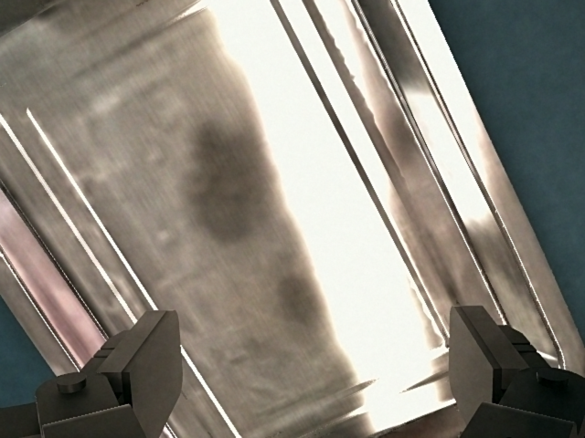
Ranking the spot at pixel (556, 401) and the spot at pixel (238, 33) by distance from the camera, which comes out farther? the spot at pixel (238, 33)
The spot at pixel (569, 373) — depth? around 10.6 cm
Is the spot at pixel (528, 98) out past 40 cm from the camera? no
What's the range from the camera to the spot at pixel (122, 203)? around 23.2 cm
